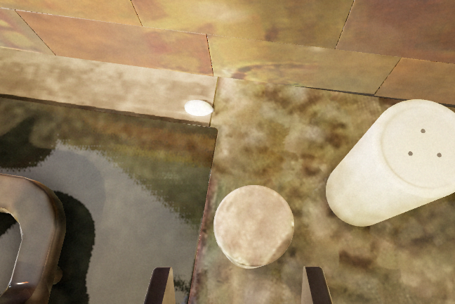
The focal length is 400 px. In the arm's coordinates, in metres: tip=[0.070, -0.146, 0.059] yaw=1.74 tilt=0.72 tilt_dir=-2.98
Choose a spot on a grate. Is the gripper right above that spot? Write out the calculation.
Grate: at (8, 192)
Where the gripper would land: (240, 278)
Gap right in the picture ≈ -0.113 m
Gap up in the picture ≈ 0.041 m
Picture right, in the arm's axes = (cos(yaw), sin(yaw)) = (cos(1.74), sin(1.74)) = (-0.168, 0.986)
Picture up, in the arm's axes = (-sin(yaw), cos(yaw)) = (-0.986, -0.168)
Move = gap right × picture right + gap up × picture up = -0.113 × (-0.168, 0.986) + 0.041 × (-0.986, -0.168) = (-0.021, -0.118) m
New position = tip + move = (0.070, -0.146) + (-0.021, -0.118) = (0.049, -0.264) m
Length of the move = √((-0.021)² + (-0.118)²) = 0.120 m
Lined up (within 0.02 m)? 0.120 ≥ 0.02, so no
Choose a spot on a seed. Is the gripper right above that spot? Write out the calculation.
Seed: at (200, 108)
Where the gripper would land: (240, 278)
Gap right in the picture ≈ -0.024 m
Gap up in the picture ≈ 0.097 m
Picture right, in the arm's axes = (cos(yaw), sin(yaw)) = (cos(1.74), sin(1.74)) = (-0.168, 0.986)
Picture up, in the arm's axes = (-sin(yaw), cos(yaw)) = (-0.986, -0.168)
Move = gap right × picture right + gap up × picture up = -0.024 × (-0.168, 0.986) + 0.097 × (-0.986, -0.168) = (-0.092, -0.040) m
New position = tip + move = (0.070, -0.146) + (-0.092, -0.040) = (-0.022, -0.186) m
Length of the move = √((-0.092)² + (-0.040)²) = 0.100 m
Lined up (within 0.02 m)? 0.100 ≥ 0.02, so no
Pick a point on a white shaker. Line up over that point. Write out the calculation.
White shaker: at (418, 171)
Where the gripper would land: (240, 278)
Gap right in the picture ≈ 0.064 m
Gap up in the picture ≈ 0.038 m
Picture right, in the arm's axes = (cos(yaw), sin(yaw)) = (cos(1.74), sin(1.74)) = (-0.168, 0.986)
Picture up, in the arm's axes = (-sin(yaw), cos(yaw)) = (-0.986, -0.168)
Move = gap right × picture right + gap up × picture up = 0.064 × (-0.168, 0.986) + 0.038 × (-0.986, -0.168) = (-0.048, 0.057) m
New position = tip + move = (0.070, -0.146) + (-0.048, 0.057) = (0.022, -0.089) m
Length of the move = √((-0.048)² + 0.057²) = 0.075 m
Lined up to begin with (within 0.02 m)? 0.075 ≥ 0.02, so no
